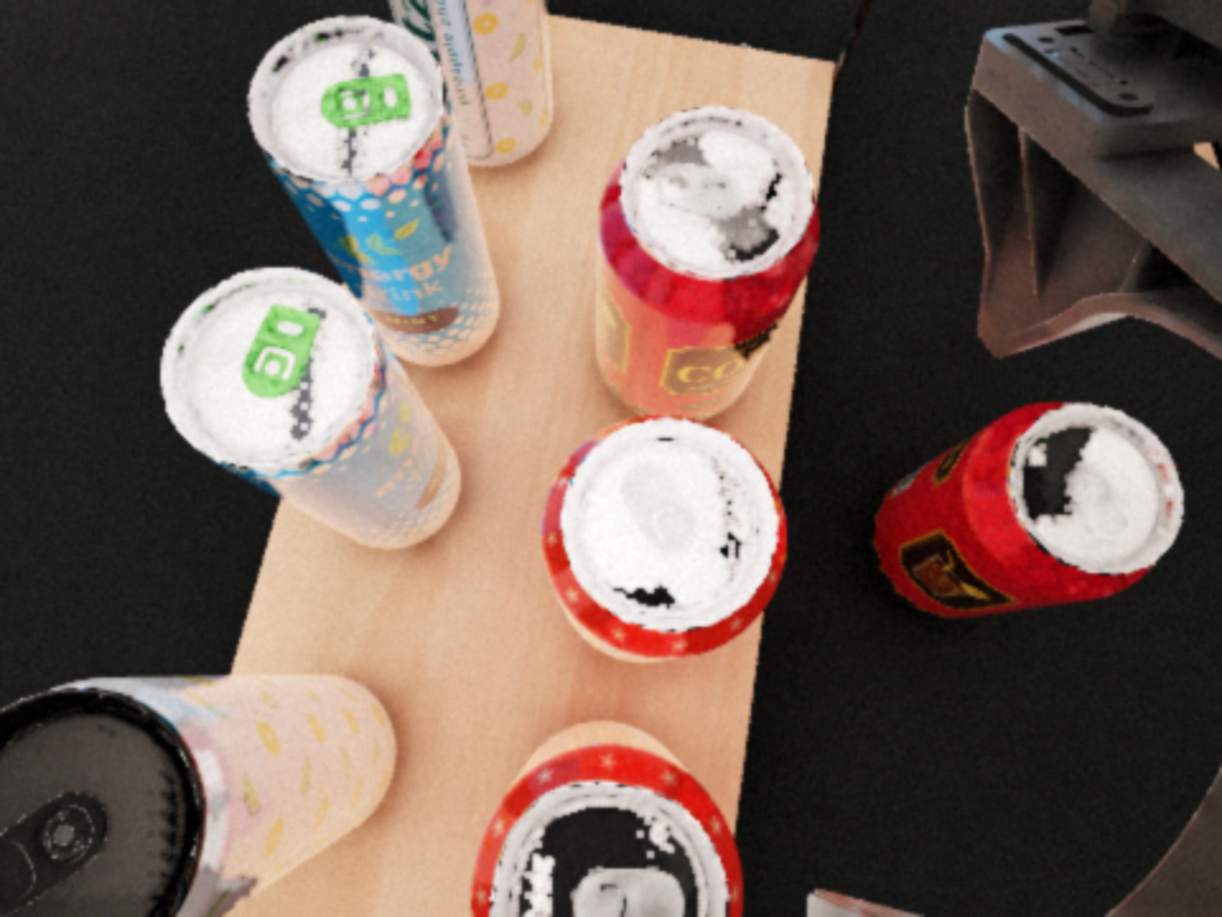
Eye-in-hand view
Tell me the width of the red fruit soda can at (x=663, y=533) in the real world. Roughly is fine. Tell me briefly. roughly 6 centimeters
